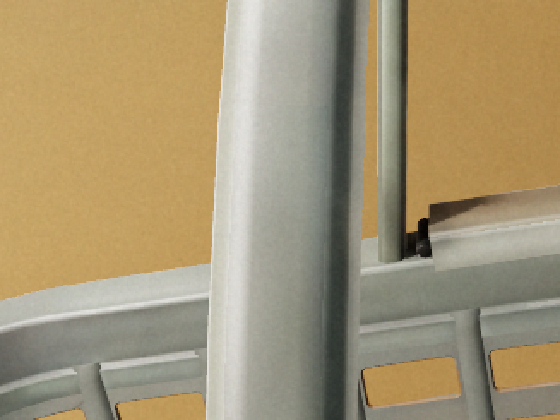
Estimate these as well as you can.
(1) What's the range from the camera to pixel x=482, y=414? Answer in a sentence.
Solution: Its depth is about 39.7 centimeters.
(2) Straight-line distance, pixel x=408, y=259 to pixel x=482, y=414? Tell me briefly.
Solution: Just about 5.0 centimeters.
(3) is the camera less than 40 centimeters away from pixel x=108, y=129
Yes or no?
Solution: no
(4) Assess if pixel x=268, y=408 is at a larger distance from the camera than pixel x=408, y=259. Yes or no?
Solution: no
